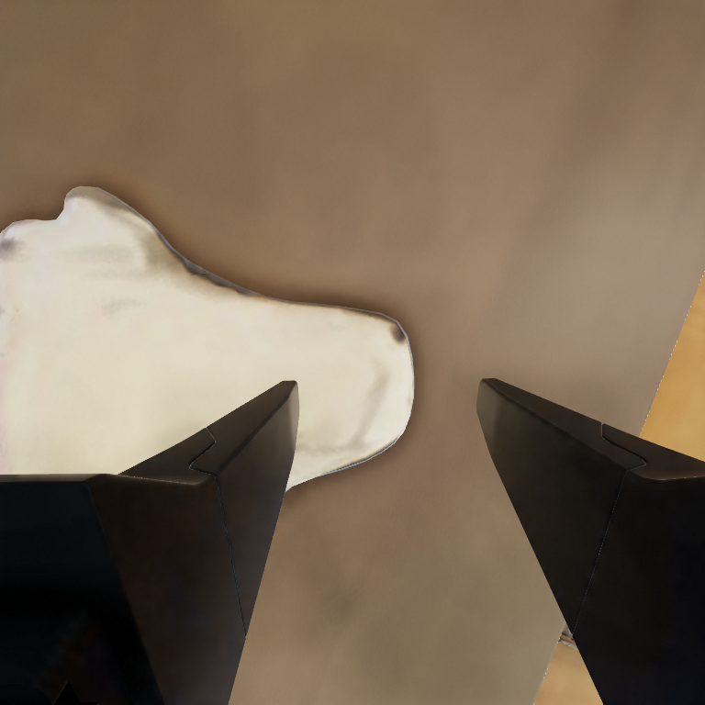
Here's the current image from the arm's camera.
So how far away from us is the spot at column 446, row 221 in this picture (centimetres)?
Approximately 17.9 cm

Please tell me the depth of the spot at column 363, row 464 as seen from the camera. Use centimetres.
Approximately 17.5 cm

how far is the spot at column 280, row 665 from the spot at column 68, row 121 in real life
Use centimetres.
Approximately 27.1 cm

What's the depth to the spot at column 68, row 121 (centimetres)?
Approximately 18.3 cm

Looking at this photo, what's the depth of the spot at column 503, row 308 (centimetres)?
Approximately 17.7 cm

Could you work out the distance between the spot at column 130, row 242 and the spot at column 446, row 221 (centimetres)?
Approximately 14.2 cm

Give me the direct distance from the spot at column 363, row 464 to the spot at column 113, row 359. Use centimetres.
Approximately 11.7 cm

